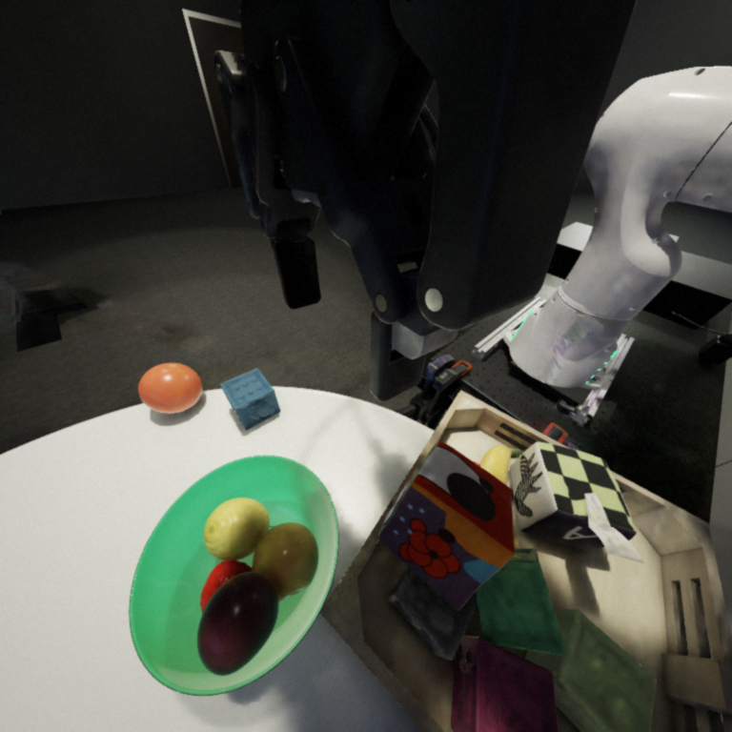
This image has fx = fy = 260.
Compute the depth of the green block at (516, 585) in camera coordinates. No need to be exact.
=> 21 centimeters
Between the dark rounded toy at (237, 631) and the blue block at (256, 397), which is nearer the lens?
=> The dark rounded toy
Please compute the straight-line distance between the orange ball at (161, 395) and the blue block at (256, 397). No need to be exact.
=> 12 centimeters
